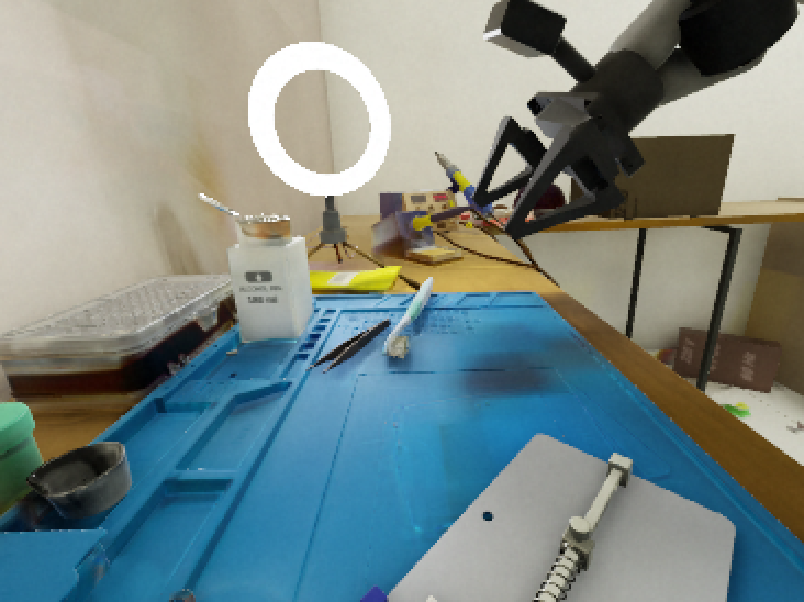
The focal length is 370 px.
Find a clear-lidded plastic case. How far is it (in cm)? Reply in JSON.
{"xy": [137, 332], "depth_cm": 22.5}
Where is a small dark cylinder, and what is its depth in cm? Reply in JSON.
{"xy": [69, 473], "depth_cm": 16.6}
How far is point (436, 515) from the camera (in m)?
0.152
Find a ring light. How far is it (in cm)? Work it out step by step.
Position in the image: (374, 99)
Edges: (259, 153), (384, 155)
Span in the image = sqrt((384 - 259)^2 + (155 - 153)^2) = 125 px
Actual span ≈ 14.4 cm
Depth = focal length * actual span / span in the image = 370 * 14.4 / 125 = 42.6 cm
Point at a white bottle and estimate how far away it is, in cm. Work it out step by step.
Position in the image: (271, 271)
Edges: (265, 246), (277, 340)
Span in the image = sqrt((277 - 265)^2 + (340 - 246)^2) = 95 px
Actual span ≈ 8.0 cm
Depth = focal length * actual span / span in the image = 370 * 8.0 / 95 = 31.2 cm
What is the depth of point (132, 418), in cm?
20.6
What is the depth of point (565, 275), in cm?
157.0
